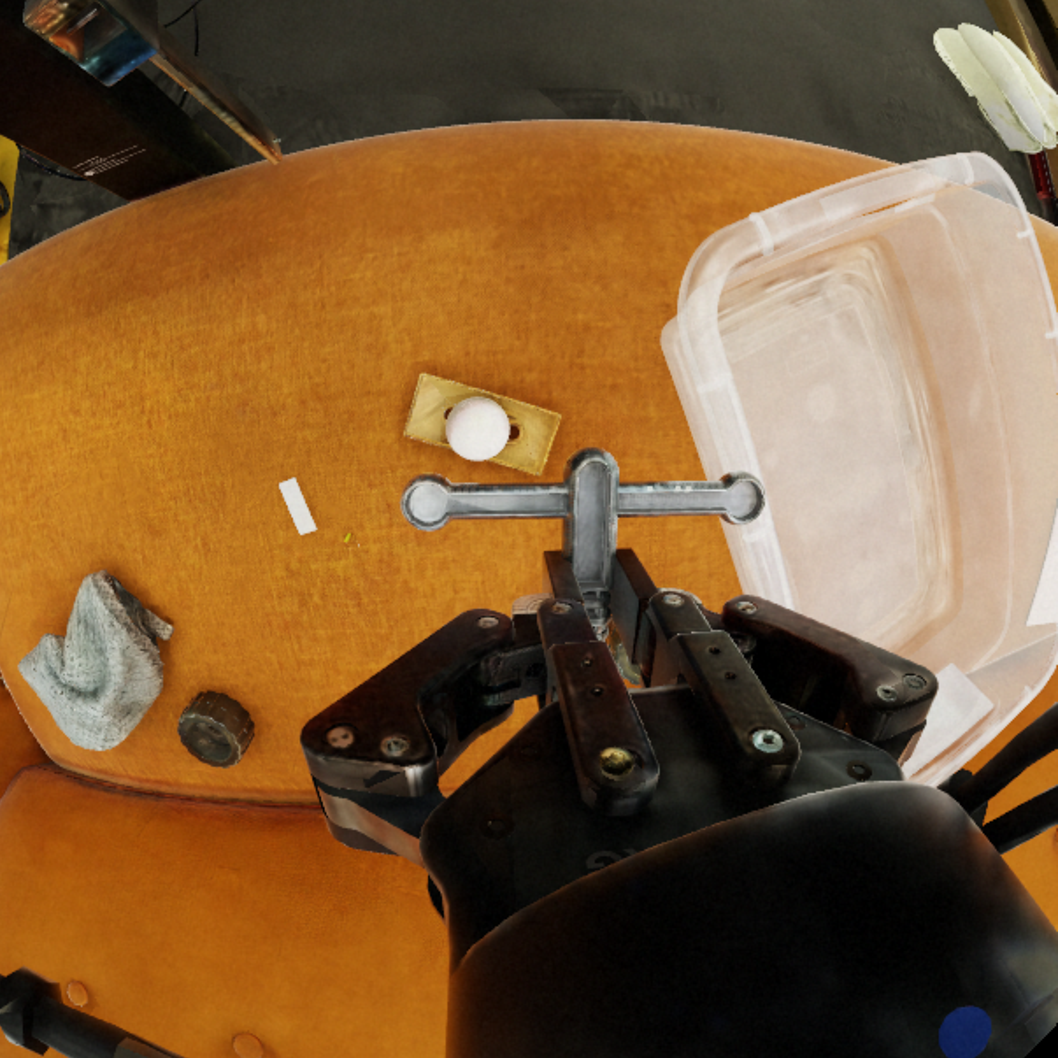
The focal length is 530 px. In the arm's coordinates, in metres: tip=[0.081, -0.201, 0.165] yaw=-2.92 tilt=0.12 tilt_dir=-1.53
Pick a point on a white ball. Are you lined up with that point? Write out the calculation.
White ball: pixel (476, 437)
Going straight down, the gripper lands at: (533, 495)
Offset right in the image ≈ -0.036 m
Offset up in the image ≈ 0.040 m
Image right, in the arm's axes = (cos(yaw), sin(yaw)) = (cos(-2.92), sin(-2.92)) = (-0.976, -0.220)
Image up, in the arm's axes = (-sin(yaw), cos(yaw)) = (0.220, -0.976)
Move = offset right × image right + offset up × image up = -0.036 × (-0.976, -0.220) + 0.040 × (0.220, -0.976) = (0.044, -0.031) m
Goal = tip + move = (0.081, -0.201) + (0.044, -0.031) = (0.125, -0.232) m
Length of the move = √(0.044² + (-0.031)²) = 0.054 m
Lined up (within 0.02 m)? 0.054 ≥ 0.02, so no
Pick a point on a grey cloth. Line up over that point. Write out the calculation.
Grey cloth: pixel (85, 702)
Going straight down, the gripper lands at: (533, 495)
Offset right in the image ≈ -0.328 m
Offset up in the image ≈ -0.135 m
Image right, in the arm's axes = (cos(yaw), sin(yaw)) = (cos(-2.92), sin(-2.92)) = (-0.976, -0.220)
Image up, in the arm's axes = (-sin(yaw), cos(yaw)) = (0.220, -0.976)
Move = offset right × image right + offset up × image up = -0.328 × (-0.976, -0.220) + (-0.135) × (0.220, -0.976) = (0.290, 0.204) m
Goal = tip + move = (0.081, -0.201) + (0.290, 0.204) = (0.371, 0.003) m
Length of the move = √(0.290² + 0.204²) = 0.355 m
Lined up already (within 0.02 m)? 0.355 ≥ 0.02, so no
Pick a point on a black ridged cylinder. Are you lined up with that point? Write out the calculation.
Black ridged cylinder: pixel (216, 736)
Going straight down, the gripper lands at: (533, 495)
Offset right in the image ≈ -0.255 m
Offset up in the image ≈ -0.195 m
Image right, in the arm's axes = (cos(yaw), sin(yaw)) = (cos(-2.92), sin(-2.92)) = (-0.976, -0.220)
Image up, in the arm's axes = (-sin(yaw), cos(yaw)) = (0.220, -0.976)
Move = offset right × image right + offset up × image up = -0.255 × (-0.976, -0.220) + (-0.195) × (0.220, -0.976) = (0.206, 0.246) m
Goal = tip + move = (0.081, -0.201) + (0.206, 0.246) = (0.287, 0.045) m
Length of the move = √(0.206² + 0.246²) = 0.321 m
Lined up (within 0.02 m)? 0.321 ≥ 0.02, so no
